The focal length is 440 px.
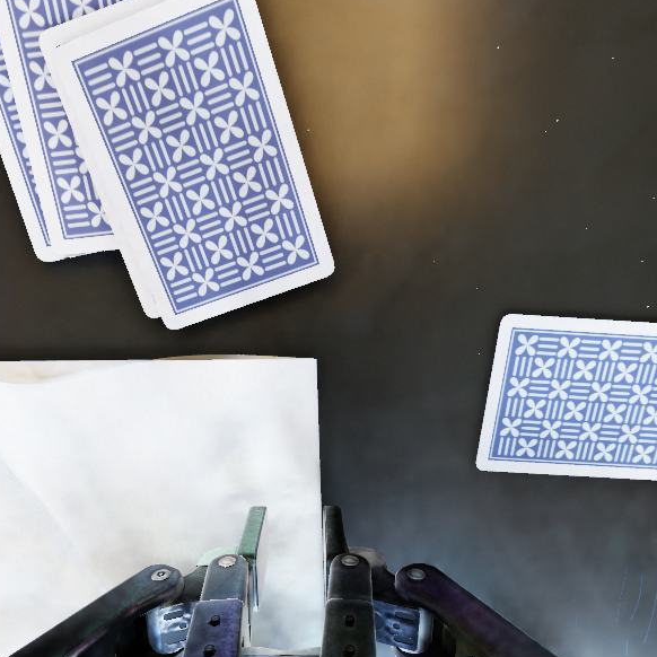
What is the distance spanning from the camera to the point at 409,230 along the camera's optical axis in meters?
0.171

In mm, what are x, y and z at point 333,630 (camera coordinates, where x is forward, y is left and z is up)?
(83, -1, -67)

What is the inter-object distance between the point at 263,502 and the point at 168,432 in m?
0.049

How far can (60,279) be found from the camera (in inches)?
6.56

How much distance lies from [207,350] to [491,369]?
11.2 cm

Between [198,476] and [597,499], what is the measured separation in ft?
0.560

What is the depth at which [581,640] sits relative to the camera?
18.2 centimetres

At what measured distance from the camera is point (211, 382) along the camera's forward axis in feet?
0.553

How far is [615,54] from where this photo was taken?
171mm

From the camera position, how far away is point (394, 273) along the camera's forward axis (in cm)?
17.1

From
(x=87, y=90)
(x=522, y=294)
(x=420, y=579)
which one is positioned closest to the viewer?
(x=420, y=579)

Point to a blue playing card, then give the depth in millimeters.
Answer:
[645, 427], 176 millimeters

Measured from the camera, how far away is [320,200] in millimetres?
169

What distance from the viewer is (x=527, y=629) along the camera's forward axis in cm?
18.1

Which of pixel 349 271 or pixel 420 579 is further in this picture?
pixel 349 271

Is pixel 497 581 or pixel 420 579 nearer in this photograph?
pixel 420 579

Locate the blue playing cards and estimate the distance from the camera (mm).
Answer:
[218,202], 156 mm

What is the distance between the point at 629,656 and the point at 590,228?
19.8 centimetres

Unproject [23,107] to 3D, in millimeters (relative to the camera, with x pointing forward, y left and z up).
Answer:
(156, 98, 67)
